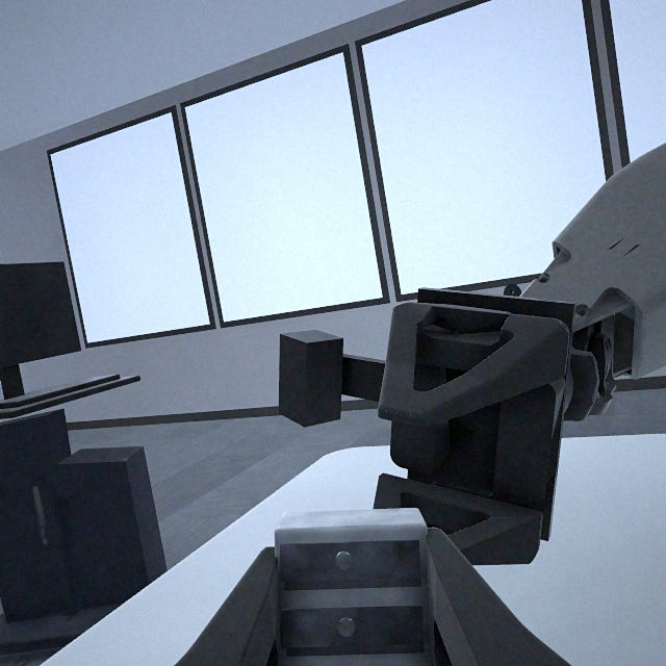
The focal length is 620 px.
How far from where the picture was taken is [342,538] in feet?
0.337

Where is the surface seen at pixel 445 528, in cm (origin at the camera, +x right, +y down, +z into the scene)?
(4.7, 8.1, 25.7)

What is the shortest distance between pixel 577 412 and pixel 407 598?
23.5 cm

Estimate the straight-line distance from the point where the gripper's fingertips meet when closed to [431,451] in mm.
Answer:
153

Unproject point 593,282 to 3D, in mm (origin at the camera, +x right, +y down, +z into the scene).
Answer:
(141, -27, 336)

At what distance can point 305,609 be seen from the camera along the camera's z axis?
10.2 centimetres

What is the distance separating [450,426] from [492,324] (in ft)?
0.208

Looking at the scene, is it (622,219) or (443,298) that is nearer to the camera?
(443,298)

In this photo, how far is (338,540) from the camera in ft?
0.337

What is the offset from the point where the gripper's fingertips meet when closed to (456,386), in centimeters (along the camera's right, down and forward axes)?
(3.5, -2.5, 8.2)

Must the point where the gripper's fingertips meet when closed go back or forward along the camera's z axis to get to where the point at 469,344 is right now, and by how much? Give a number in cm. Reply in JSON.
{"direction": "forward", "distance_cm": 11.7}

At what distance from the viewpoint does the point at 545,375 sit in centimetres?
21.4

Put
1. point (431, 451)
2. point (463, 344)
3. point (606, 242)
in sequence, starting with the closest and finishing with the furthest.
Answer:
point (463, 344) < point (431, 451) < point (606, 242)

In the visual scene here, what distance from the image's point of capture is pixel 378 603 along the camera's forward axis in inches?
4.02

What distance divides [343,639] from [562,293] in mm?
277

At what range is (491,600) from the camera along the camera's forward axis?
80 millimetres

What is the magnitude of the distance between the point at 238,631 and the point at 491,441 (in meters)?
0.205

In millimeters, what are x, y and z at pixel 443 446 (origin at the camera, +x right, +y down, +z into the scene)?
(48, 49, 268)

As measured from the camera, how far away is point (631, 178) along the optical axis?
36.1cm

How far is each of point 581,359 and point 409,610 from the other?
23.3 cm

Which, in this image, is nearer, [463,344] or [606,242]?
[463,344]

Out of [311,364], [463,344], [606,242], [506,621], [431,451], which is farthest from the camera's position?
[606,242]

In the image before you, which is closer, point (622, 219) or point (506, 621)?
point (506, 621)

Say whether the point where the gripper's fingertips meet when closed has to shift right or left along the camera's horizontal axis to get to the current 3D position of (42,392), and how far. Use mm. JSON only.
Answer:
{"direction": "left", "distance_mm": 884}

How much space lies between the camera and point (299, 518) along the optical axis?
0.359 feet

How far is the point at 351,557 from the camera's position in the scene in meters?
0.101

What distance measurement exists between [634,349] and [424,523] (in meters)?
0.305
